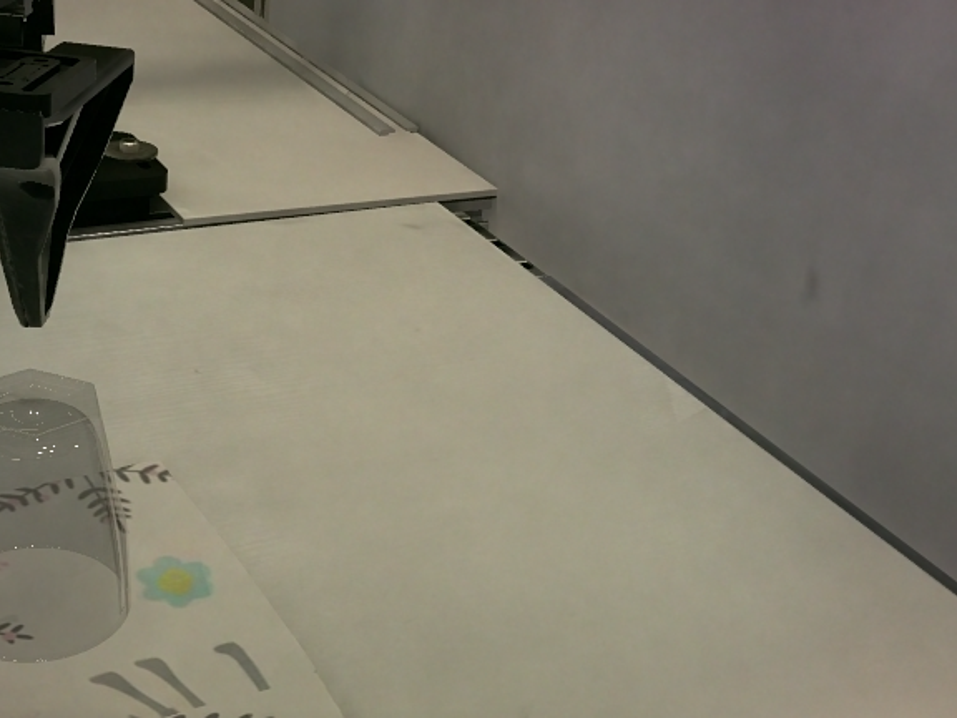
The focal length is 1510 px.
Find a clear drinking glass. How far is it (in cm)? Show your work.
Location: (44, 577)
Edge pixels: (33, 368), (33, 663)
Apparent size = 663 − 368 = 295 px
True size ≈ 9.0 cm
Depth = focal length × true size / apparent size = 1510 × 9.0 / 295 = 46.1 cm
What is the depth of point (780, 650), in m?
0.508
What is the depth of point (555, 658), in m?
0.493
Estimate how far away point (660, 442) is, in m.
0.624
